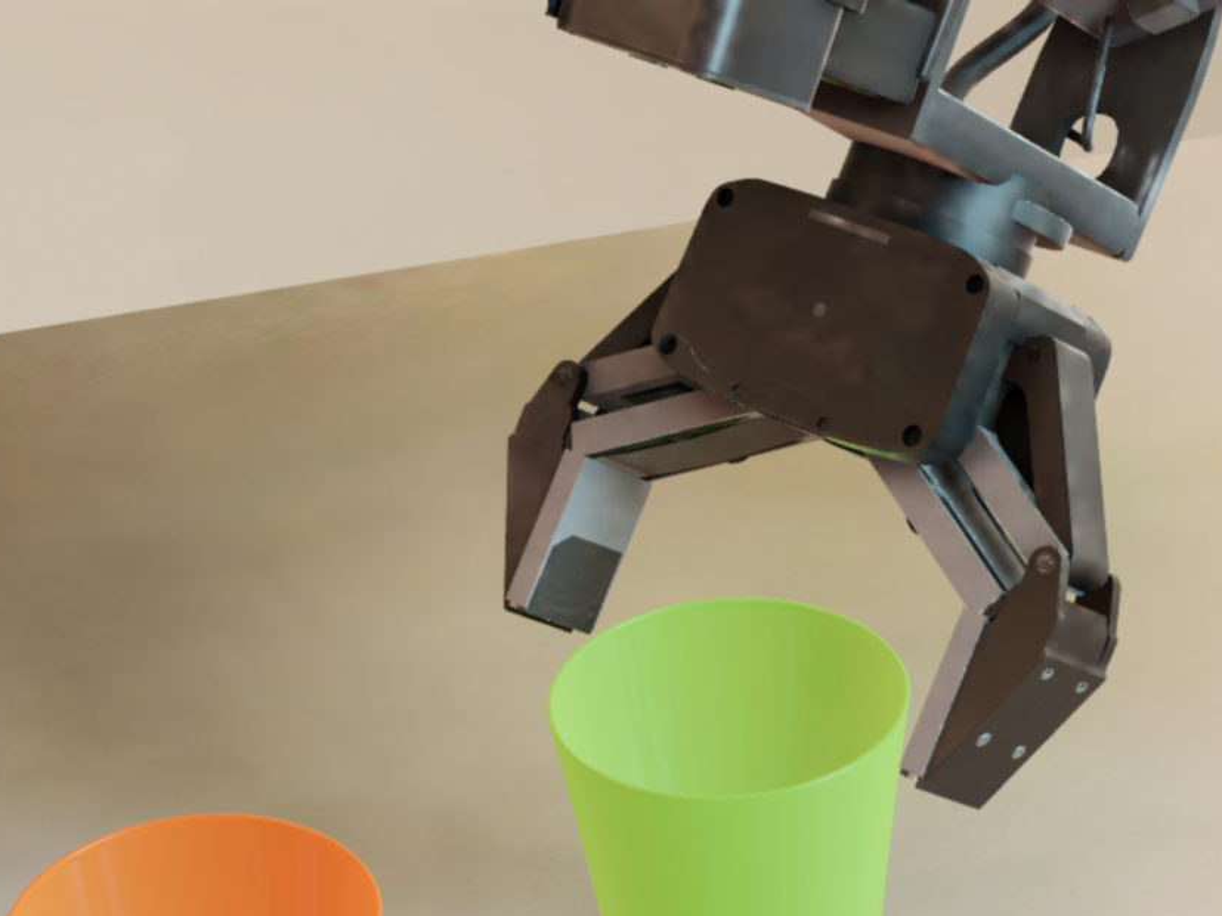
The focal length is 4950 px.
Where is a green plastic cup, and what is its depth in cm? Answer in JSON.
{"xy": [746, 730], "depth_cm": 112.1}
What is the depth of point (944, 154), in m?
1.034
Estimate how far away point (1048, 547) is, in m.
1.024
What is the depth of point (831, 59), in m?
0.998
